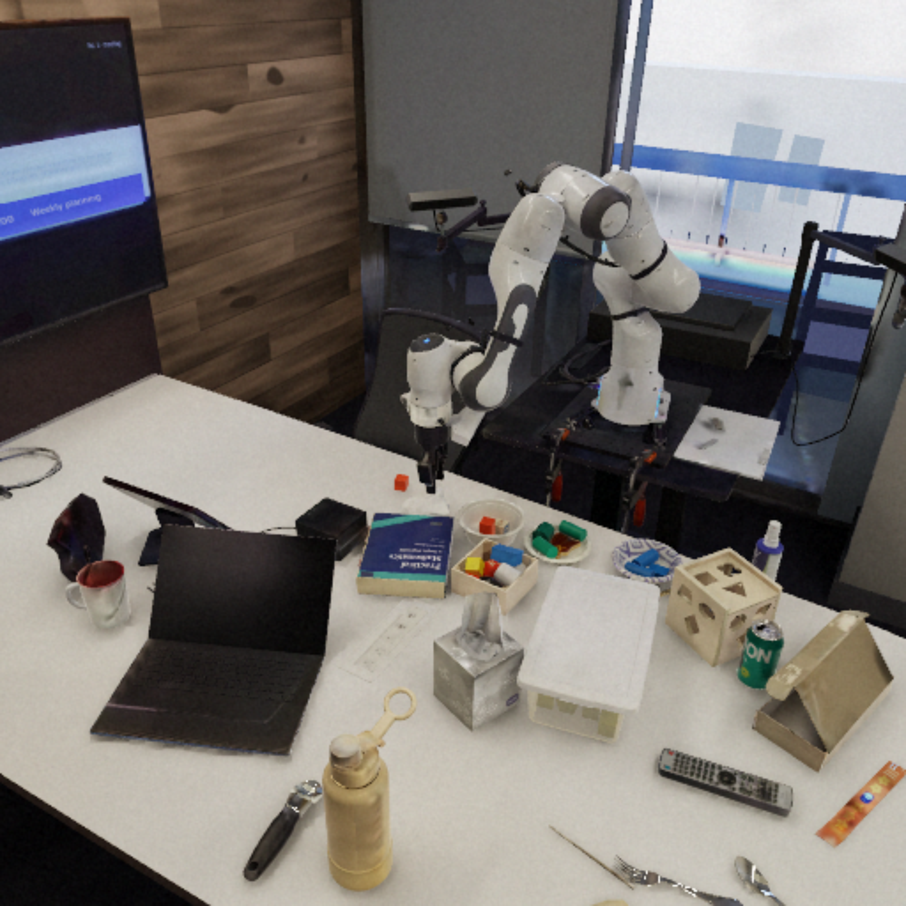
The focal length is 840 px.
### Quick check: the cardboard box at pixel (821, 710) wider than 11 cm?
Yep.

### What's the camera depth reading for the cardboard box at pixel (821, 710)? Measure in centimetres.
137 cm.

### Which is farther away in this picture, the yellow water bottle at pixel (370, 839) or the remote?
The remote.

